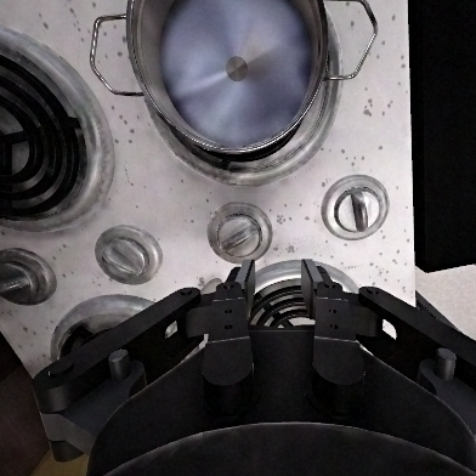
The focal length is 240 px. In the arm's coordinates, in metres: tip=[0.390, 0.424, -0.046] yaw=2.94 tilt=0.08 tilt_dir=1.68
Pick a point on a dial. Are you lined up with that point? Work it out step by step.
Dial: at (358, 209)
Where the gripper would land: (275, 248)
Gap right in the picture ≈ 0.059 m
Gap up in the picture ≈ 0.037 m
Picture right, in the arm's axes = (cos(yaw), sin(yaw)) = (cos(2.94), sin(2.94)) = (-0.980, 0.200)
Picture up, in the arm's axes = (-sin(yaw), cos(yaw)) = (-0.200, -0.980)
Move = gap right × picture right + gap up × picture up = 0.059 × (-0.980, 0.200) + 0.037 × (-0.200, -0.980) = (-0.065, -0.024) m
Target = tip + move = (0.390, 0.424) + (-0.065, -0.024) = (0.325, 0.400) m
Length of the move = √((-0.065)² + (-0.024)²) = 0.069 m
Lined up (within 0.02 m)? 0.069 ≥ 0.02, so no
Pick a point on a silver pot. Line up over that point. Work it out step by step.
Silver pot: at (244, 28)
Where the gripper would land: (275, 248)
Gap right in the picture ≈ -0.018 m
Gap up in the picture ≈ 0.143 m
Picture right, in the arm's axes = (cos(yaw), sin(yaw)) = (cos(2.94), sin(2.94)) = (-0.980, 0.200)
Picture up, in the arm's axes = (-sin(yaw), cos(yaw)) = (-0.200, -0.980)
Move = gap right × picture right + gap up × picture up = -0.018 × (-0.980, 0.200) + 0.143 × (-0.200, -0.980) = (-0.011, -0.144) m
Target = tip + move = (0.390, 0.424) + (-0.011, -0.144) = (0.379, 0.280) m
Length of the move = √((-0.011)² + (-0.144)²) = 0.144 m
Lined up before the move (within 0.02 m)? 0.144 ≥ 0.02, so no
